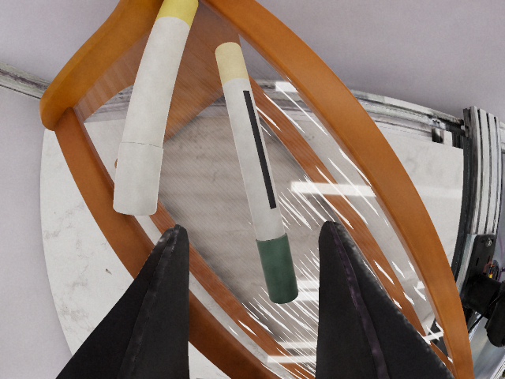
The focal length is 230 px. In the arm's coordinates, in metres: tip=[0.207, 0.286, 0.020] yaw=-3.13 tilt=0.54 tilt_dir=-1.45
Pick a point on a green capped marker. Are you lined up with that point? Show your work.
Green capped marker: at (271, 211)
Spot straight below the gripper: (256, 241)
Error right in the image ≈ 0.006 m
Error up in the image ≈ 0.016 m
Image right, in the arm's axes = (cos(yaw), sin(yaw)) = (cos(-3.13), sin(-3.13)) = (-1.000, -0.012)
Image up, in the arm's axes = (-sin(yaw), cos(yaw)) = (0.012, -1.000)
Move = error right × image right + error up × image up = 0.006 × (-1.000, -0.012) + 0.016 × (0.012, -1.000) = (-0.006, -0.016) m
Target = tip + move = (0.207, 0.286) + (-0.006, -0.016) = (0.201, 0.270) m
Length of the move = √((-0.006)² + (-0.016)²) = 0.017 m
Lined up (within 0.02 m)? 0.017 < 0.02, so yes
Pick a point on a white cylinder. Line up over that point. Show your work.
White cylinder: at (147, 104)
Spot straight below the gripper: (256, 241)
Error right in the image ≈ -0.045 m
Error up in the image ≈ 0.061 m
Image right, in the arm's axes = (cos(yaw), sin(yaw)) = (cos(-3.13), sin(-3.13)) = (-1.000, -0.012)
Image up, in the arm's axes = (-sin(yaw), cos(yaw)) = (0.012, -1.000)
Move = error right × image right + error up × image up = -0.045 × (-1.000, -0.012) + 0.061 × (0.012, -1.000) = (0.046, -0.060) m
Target = tip + move = (0.207, 0.286) + (0.046, -0.060) = (0.253, 0.226) m
Length of the move = √(0.046² + (-0.060)²) = 0.076 m
Lined up before the move (within 0.02 m)? 0.076 ≥ 0.02, so no
